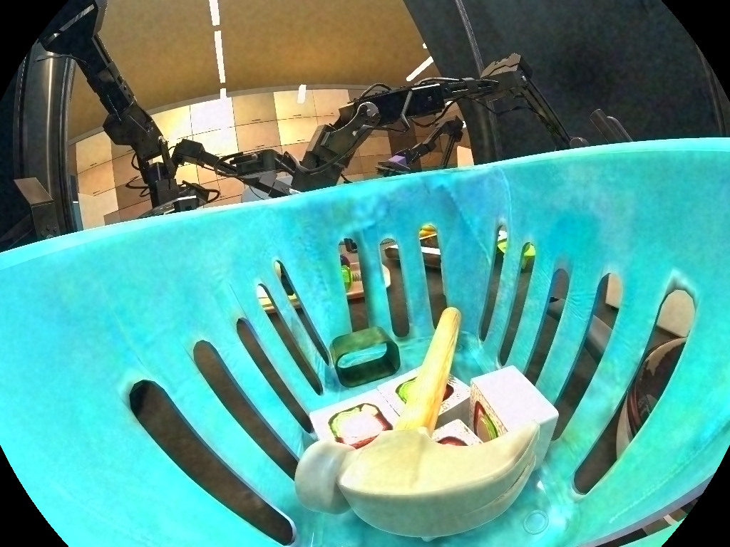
Query: distance from the spot at pixel (269, 190) to the green band seen at (380, 369), in centimeters? Number only.
Result: 58.0
Query: please estimate depth for the hammer seen at (397, 496)
Use centimeters. Number only.
Result: 5.2
Query: Given 13 centimeters, is the green band seen at (380, 369) nearer the camera than that?
Result: No
